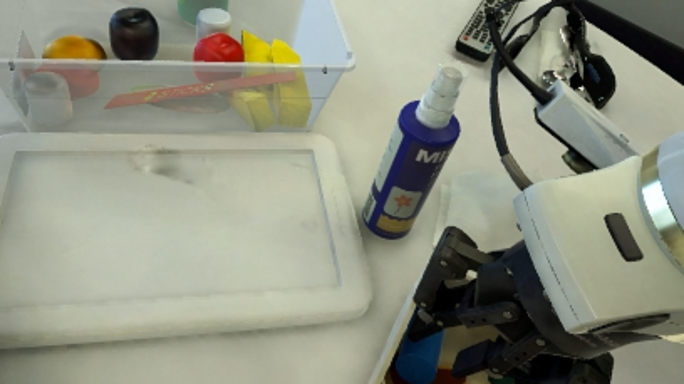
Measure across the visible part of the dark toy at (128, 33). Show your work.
Real span ~ 5.2 cm
Edge pixels: (108, 33), (158, 33)
Apparent span = 158 - 108 = 50 px
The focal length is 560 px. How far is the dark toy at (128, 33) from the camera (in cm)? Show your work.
Distance = focal length * real span / apparent span = 560 * 5.2 / 50 = 58.2 cm
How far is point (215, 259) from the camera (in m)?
0.48
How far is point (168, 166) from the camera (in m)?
0.54
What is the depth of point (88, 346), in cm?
42.0
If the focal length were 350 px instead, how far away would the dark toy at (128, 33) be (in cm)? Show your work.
Distance = focal length * real span / apparent span = 350 * 5.2 / 50 = 36.4 cm
